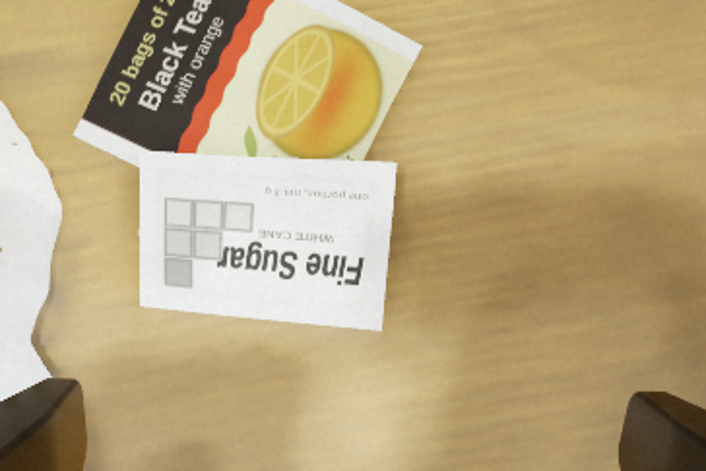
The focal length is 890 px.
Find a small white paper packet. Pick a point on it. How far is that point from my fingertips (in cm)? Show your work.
Where the fingertips would meet: at (357, 424), depth ≈ 11.4 cm
Small white paper packet: at (247, 258), depth ≈ 19.6 cm
Ahead = object depth - fingertip depth = 19.6 - 11.4 = 8.2 cm
Right of the fingertips ≈ -2.2 cm
Down from the fingertips ≈ -3.2 cm
Distance = sqrt(ahead^2 + right^2 + down^2) = sqrt(8.2^2 + (-2.2)^2 + (-3.2)^2) = 9.1 cm
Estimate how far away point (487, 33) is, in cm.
21.5
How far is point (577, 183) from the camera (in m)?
0.211
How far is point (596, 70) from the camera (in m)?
0.215
